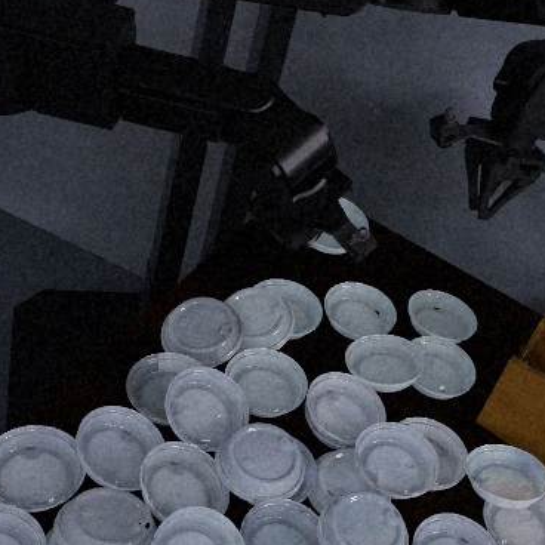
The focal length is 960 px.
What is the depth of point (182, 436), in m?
0.933
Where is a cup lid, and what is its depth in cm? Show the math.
Pixel: (394, 370)
Edges: (346, 363), (425, 363)
Span in the image = 425 - 346 = 79 px
Physical span: about 9.0 cm
Depth = focal length * physical span / span in the image = 960 * 9.0 / 79 = 109.4 cm
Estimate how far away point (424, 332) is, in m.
1.169
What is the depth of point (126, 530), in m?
0.839
